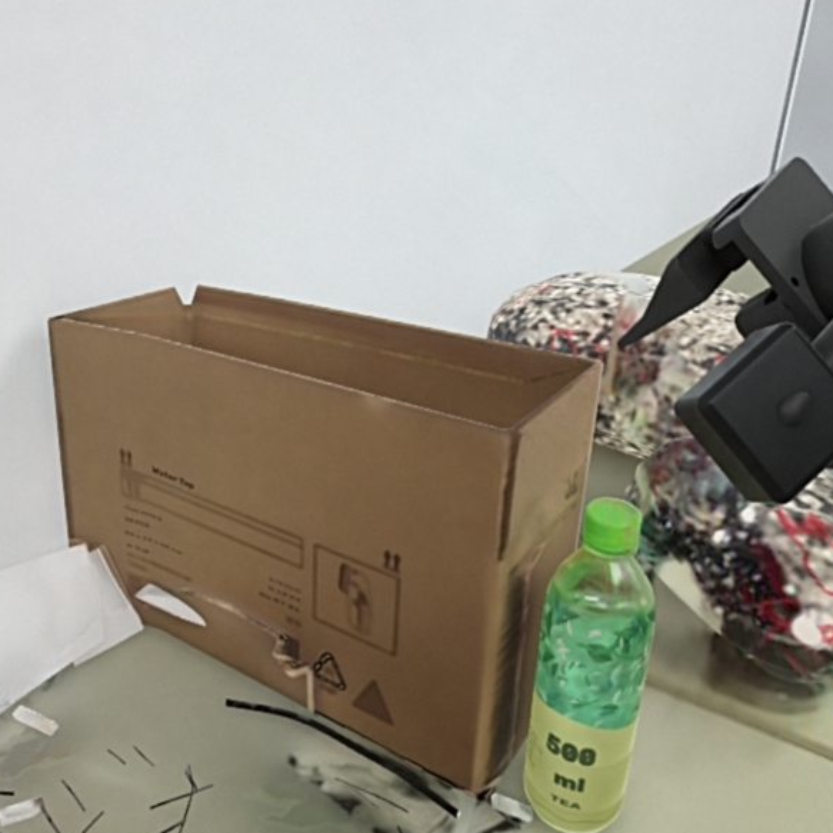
[request] Depth reading at the tea bottle @ (x=607, y=603)?
[reply] Approximately 46.9 cm
[request] I need the width of the tea bottle @ (x=607, y=603).
[reply] Approximately 6.0 cm
[request] Compute the depth of the brown cardboard box in camera coordinates.
[reply] Approximately 55.2 cm
